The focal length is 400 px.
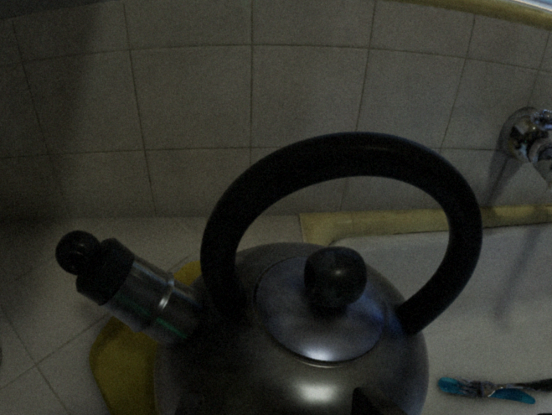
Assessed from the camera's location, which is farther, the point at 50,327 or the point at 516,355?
the point at 516,355

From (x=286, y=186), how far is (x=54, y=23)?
28.2cm

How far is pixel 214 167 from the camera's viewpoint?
415mm

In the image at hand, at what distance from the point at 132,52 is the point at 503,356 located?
0.640 metres

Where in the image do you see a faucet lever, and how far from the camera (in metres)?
[544, 118], 0.311 metres

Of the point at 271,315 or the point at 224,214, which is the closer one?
the point at 224,214

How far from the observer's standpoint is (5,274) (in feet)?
1.193

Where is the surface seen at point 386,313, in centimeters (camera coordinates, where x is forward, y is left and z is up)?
(21.7, -6.4, -6.0)

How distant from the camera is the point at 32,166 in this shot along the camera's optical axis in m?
0.383

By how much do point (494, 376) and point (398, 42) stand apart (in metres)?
0.480

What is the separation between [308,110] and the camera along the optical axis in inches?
15.00

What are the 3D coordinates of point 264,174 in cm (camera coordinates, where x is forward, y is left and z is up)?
(15.6, 0.5, 1.3)

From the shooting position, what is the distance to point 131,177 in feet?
1.347

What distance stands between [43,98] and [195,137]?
16.1 centimetres

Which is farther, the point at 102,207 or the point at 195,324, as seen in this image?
the point at 102,207

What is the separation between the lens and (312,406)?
17.3 centimetres

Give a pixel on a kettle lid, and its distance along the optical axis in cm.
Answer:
(321, 316), 19.7 cm

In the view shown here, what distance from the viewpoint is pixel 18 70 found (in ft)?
1.010

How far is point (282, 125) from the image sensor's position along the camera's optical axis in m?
0.389
